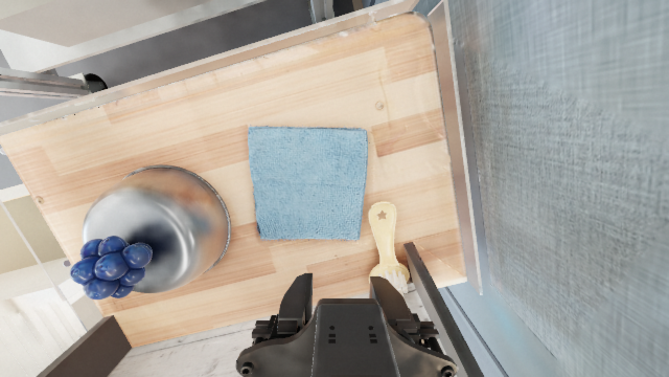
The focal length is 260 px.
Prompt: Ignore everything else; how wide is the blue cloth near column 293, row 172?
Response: 10.4 cm.

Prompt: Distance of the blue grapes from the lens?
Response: 17.7 cm.

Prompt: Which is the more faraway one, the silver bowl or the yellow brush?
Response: The yellow brush.

